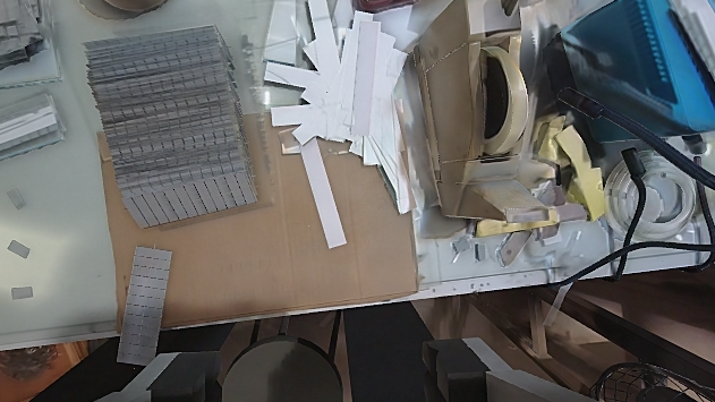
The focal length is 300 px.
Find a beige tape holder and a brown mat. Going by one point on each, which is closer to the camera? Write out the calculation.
Beige tape holder: at (441, 90), depth ≈ 30.1 cm
Brown mat: at (256, 259), depth ≈ 33.4 cm
Compare the depths: 30.1 < 33.4
Closer to the camera: beige tape holder
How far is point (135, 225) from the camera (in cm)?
33.0
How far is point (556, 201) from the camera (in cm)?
34.5
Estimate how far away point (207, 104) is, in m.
0.30
